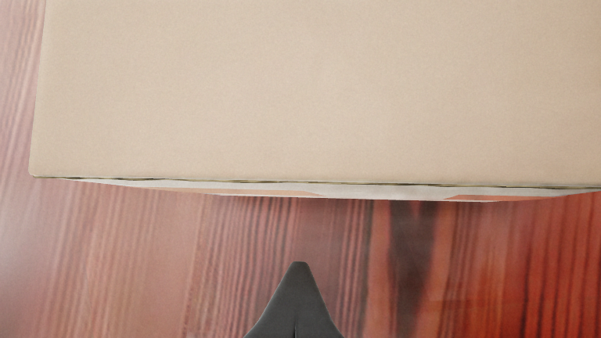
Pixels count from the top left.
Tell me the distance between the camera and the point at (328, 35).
Its depth is about 77mm.
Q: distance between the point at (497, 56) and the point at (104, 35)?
Around 94mm, point to point.
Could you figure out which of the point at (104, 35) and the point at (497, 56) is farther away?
Looks like the point at (104, 35).
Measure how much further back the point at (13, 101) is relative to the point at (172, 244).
Around 51mm deeper.
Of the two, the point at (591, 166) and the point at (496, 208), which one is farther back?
The farther one is the point at (496, 208).
